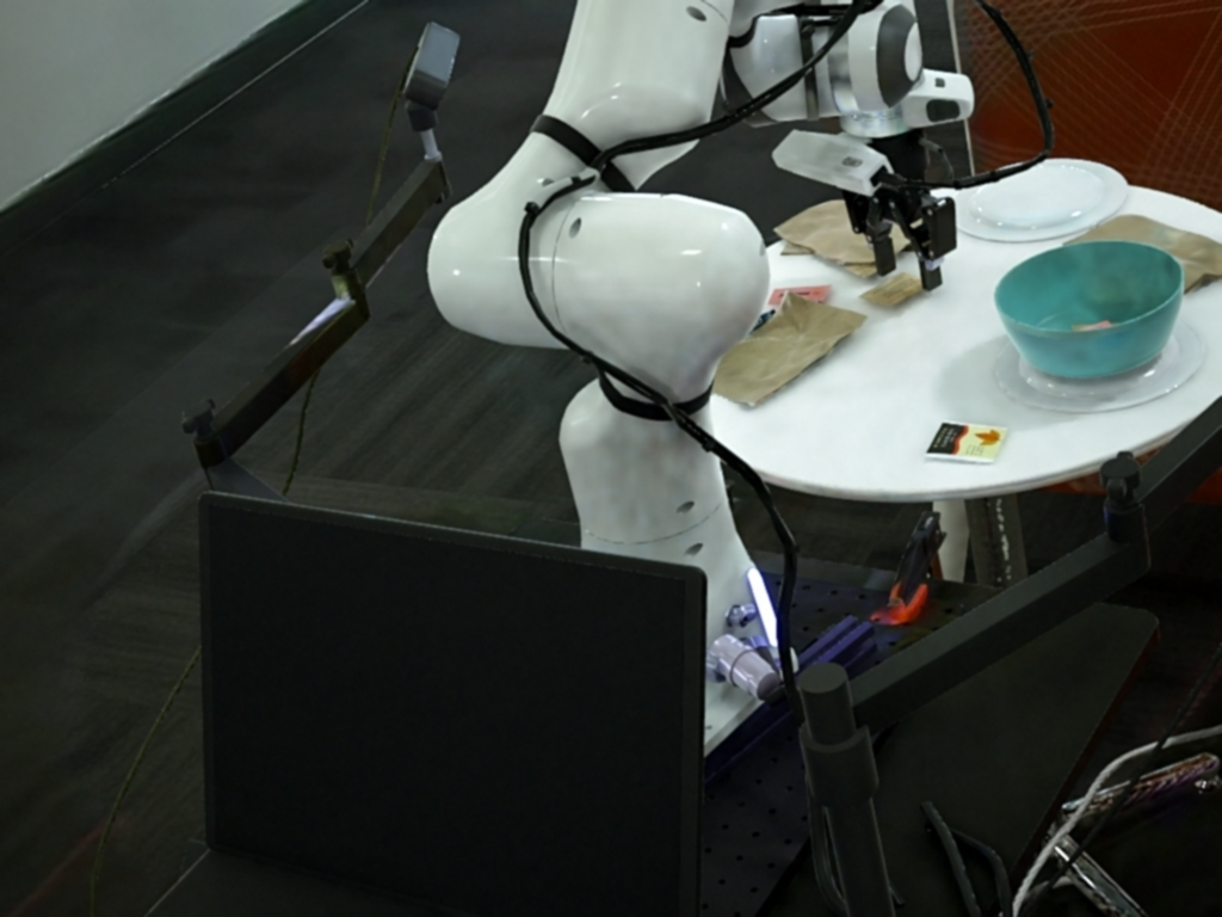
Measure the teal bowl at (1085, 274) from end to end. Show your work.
Real span ≈ 16.9 cm
Endpoints: (996, 308), (1180, 308)
Apparent span = 1180 - 996 = 184 px
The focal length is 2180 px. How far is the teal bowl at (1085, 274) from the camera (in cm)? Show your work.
Depth = focal length × real span / apparent span = 2180 × 16.9 / 184 = 200.2 cm
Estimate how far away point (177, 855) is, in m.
2.92
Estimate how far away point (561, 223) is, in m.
1.48
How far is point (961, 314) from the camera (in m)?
2.16
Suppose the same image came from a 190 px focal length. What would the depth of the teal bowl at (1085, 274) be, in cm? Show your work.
Depth = focal length × real span / apparent span = 190 × 16.9 / 184 = 17.5 cm
